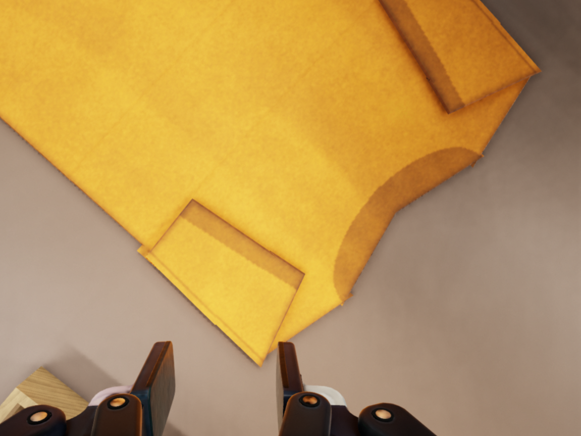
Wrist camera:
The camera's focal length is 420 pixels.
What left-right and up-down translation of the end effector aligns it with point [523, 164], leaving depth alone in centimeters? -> 23.1 cm to the right / 7.0 cm up
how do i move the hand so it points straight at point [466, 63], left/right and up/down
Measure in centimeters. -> 17.6 cm to the right / 14.8 cm up
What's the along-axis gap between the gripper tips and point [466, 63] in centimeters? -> about 19.4 cm
